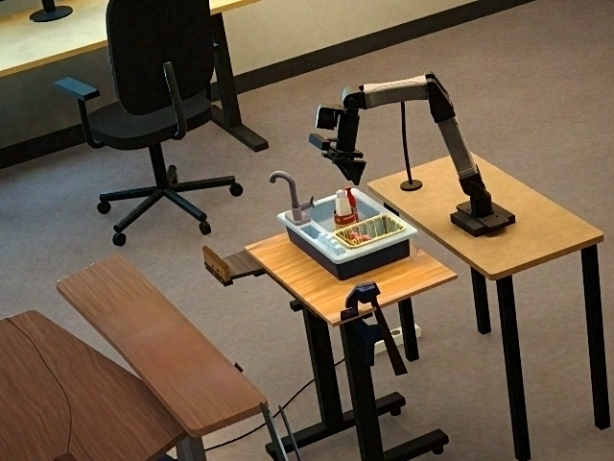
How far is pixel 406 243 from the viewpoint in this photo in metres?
4.285

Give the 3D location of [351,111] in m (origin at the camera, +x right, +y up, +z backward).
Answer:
(0.127, 0.338, -4.299)

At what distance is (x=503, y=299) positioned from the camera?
14.042 ft

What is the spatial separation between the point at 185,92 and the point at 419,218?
1828mm

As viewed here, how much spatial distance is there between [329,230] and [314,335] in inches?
13.58

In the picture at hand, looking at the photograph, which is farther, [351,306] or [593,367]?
[593,367]

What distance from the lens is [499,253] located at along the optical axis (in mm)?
4311

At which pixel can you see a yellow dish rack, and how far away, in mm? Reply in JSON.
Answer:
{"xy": [342, 239], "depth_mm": 4308}

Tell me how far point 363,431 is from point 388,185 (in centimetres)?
83.3

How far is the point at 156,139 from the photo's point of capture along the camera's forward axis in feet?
20.056

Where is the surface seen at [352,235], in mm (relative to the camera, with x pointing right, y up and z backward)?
(130, -15, -4300)

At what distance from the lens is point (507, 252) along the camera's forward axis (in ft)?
14.135

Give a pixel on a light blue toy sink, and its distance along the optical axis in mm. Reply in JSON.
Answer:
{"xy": [342, 264], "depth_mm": 4213}

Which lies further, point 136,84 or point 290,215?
point 136,84

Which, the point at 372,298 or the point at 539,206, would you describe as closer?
the point at 372,298

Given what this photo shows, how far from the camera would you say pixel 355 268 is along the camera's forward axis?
13.907 feet

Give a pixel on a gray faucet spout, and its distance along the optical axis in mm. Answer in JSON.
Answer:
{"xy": [294, 195], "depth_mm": 4380}

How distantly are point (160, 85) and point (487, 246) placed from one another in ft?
6.905

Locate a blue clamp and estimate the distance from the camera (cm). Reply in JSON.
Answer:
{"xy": [371, 292], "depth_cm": 403.0}

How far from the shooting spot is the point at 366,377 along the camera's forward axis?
4398 mm

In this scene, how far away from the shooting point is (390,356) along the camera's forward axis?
4156mm
